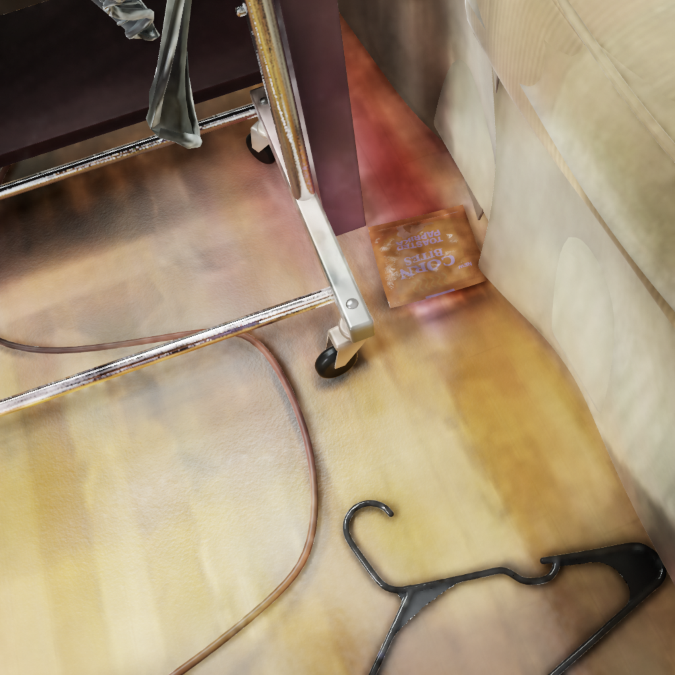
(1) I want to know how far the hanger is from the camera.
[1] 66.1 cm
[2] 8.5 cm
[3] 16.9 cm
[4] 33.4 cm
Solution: [1] 66.1 cm
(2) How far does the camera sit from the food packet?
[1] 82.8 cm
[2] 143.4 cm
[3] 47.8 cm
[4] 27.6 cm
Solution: [1] 82.8 cm
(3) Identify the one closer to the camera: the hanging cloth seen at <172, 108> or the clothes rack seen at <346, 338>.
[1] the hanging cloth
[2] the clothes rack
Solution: [1] the hanging cloth
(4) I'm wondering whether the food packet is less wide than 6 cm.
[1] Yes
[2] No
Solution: [2] No
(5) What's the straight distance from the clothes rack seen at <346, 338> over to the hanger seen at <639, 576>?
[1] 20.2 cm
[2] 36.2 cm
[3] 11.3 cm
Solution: [2] 36.2 cm
